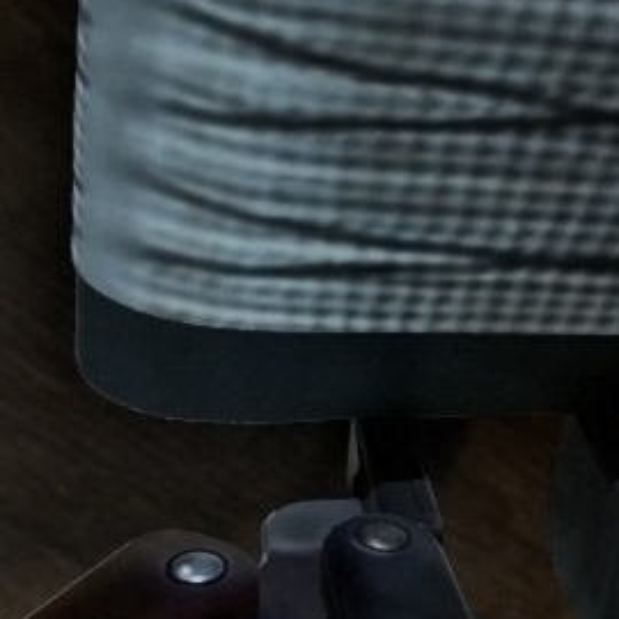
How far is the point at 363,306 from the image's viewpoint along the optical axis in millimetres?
142

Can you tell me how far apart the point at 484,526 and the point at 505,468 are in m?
0.01

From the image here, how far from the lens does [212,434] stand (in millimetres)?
177

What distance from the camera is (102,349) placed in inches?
5.77

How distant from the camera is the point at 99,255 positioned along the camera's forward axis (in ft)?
0.46

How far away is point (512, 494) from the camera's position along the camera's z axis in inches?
7.52

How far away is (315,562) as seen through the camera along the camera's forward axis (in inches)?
5.08

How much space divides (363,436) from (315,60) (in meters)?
0.05

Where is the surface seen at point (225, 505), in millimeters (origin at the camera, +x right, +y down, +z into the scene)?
(-12, 29, 183)

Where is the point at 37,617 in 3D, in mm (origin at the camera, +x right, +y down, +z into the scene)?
(-23, 26, 106)

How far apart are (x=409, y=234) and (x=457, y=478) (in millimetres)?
63

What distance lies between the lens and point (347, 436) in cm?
18.1

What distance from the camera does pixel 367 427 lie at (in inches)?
6.10

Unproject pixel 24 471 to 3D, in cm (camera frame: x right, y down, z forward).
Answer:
(-4.0, 2.2, 17.5)

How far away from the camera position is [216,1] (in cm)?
11.9
